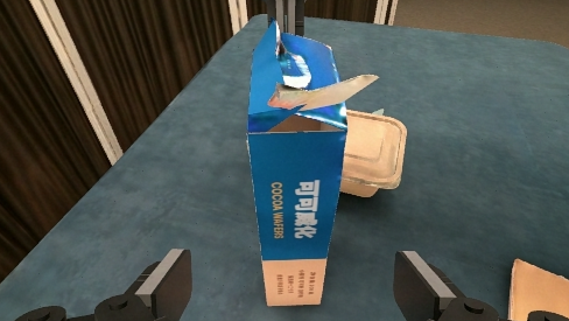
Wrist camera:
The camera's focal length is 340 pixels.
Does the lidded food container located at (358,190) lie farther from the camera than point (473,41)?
No
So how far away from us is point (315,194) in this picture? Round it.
20 centimeters
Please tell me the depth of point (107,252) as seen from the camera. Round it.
36 centimeters
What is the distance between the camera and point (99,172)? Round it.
91 centimeters
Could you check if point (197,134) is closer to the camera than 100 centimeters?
Yes
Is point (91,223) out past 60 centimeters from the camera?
No
